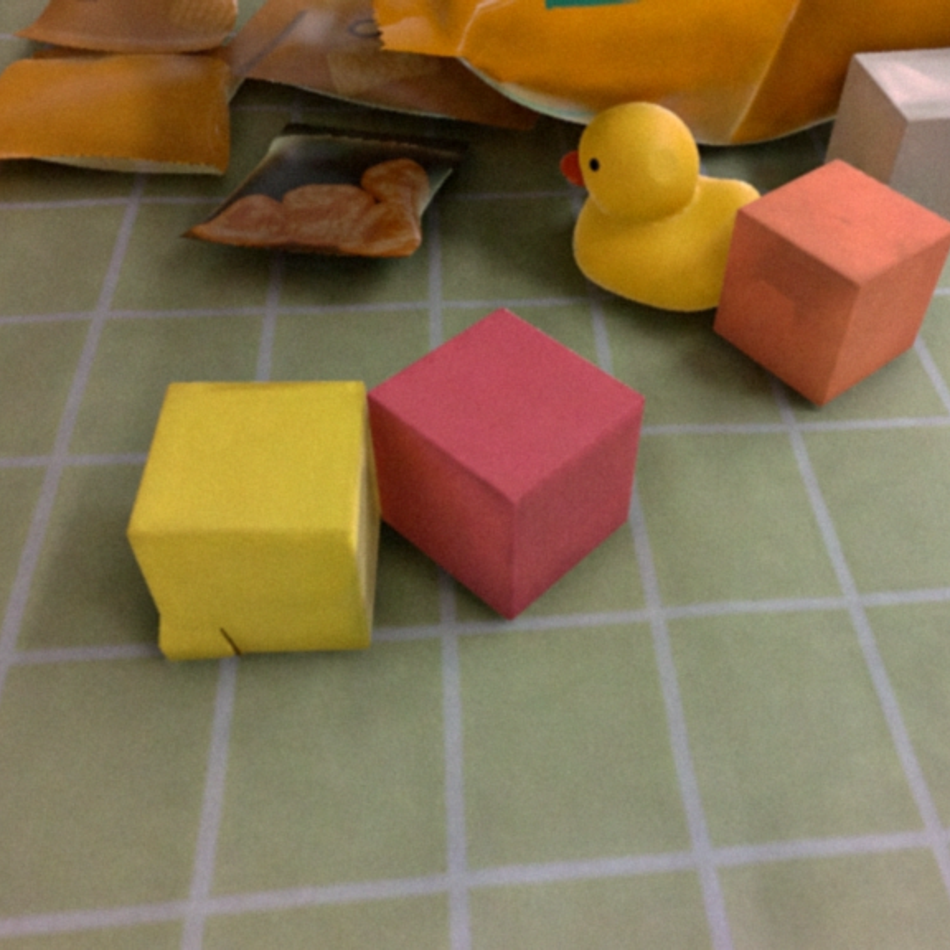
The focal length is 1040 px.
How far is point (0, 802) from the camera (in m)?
0.167
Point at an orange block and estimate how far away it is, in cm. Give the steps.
Position in the image: (860, 296)
Edge pixels: (772, 372), (879, 183)
Size in the image = √((879 − 772)² + (372 − 183)²) = 217 px
Physical size ≈ 4.9 cm
Distance from the camera = focal length × physical size ÷ size in the image = 1040 × 4.9 ÷ 217 = 23.5 cm
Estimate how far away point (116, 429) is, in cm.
22.2
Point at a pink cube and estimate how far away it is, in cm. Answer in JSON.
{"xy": [479, 465], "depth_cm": 17.3}
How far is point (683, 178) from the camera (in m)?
0.241
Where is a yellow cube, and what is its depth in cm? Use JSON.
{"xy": [238, 485], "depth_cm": 16.8}
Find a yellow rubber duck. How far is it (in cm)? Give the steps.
Position in the image: (655, 192)
Edge pixels: (616, 293), (682, 122)
Size in the image = √((682 − 616)² + (293 − 122)²) = 183 px
Physical size ≈ 4.2 cm
Distance from the camera = focal length × physical size ÷ size in the image = 1040 × 4.2 ÷ 183 = 23.9 cm
